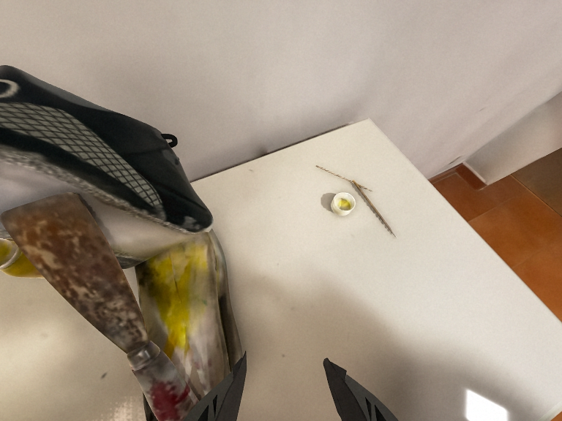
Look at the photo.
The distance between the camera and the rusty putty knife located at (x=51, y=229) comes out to 10.7 cm.
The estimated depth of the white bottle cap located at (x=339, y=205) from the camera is 27.4 cm.
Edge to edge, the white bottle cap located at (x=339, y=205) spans 3.5 cm.
